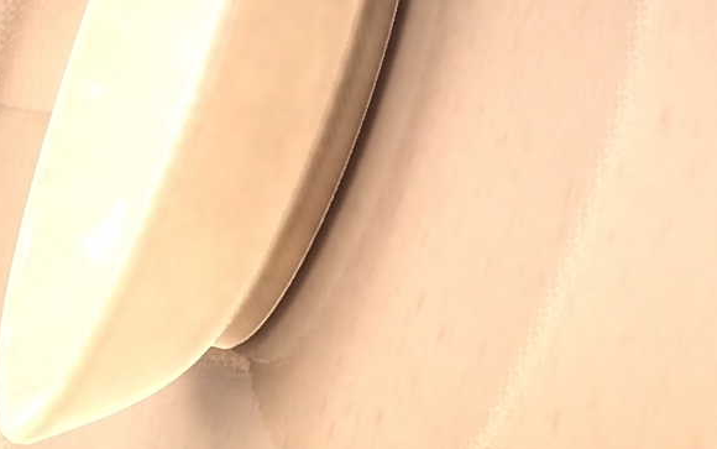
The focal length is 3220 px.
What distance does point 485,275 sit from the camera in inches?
11.55

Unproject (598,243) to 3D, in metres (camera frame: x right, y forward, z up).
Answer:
(0.020, 0.265, -0.002)

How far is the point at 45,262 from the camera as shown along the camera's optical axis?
1.363 ft

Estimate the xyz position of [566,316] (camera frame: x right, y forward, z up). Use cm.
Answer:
(1.7, 26.7, -0.8)

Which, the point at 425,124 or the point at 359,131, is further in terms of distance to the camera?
the point at 359,131

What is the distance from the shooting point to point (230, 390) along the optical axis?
0.379m

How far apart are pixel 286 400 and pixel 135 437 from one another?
7.8 cm

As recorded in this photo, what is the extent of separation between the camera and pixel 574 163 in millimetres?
278

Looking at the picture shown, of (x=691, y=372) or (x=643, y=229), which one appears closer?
(x=691, y=372)

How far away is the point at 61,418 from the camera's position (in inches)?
14.17

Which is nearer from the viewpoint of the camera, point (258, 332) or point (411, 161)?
point (411, 161)

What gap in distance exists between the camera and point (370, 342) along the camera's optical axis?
12.79 inches

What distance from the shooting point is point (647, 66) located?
0.268m

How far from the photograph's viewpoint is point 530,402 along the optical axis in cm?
26.8

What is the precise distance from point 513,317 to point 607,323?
0.084 ft

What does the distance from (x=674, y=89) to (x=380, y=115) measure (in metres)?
0.096

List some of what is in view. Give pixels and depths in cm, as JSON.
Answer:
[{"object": "small white dish", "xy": [197, 84], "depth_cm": 33.4}]

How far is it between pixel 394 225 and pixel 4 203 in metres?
0.306
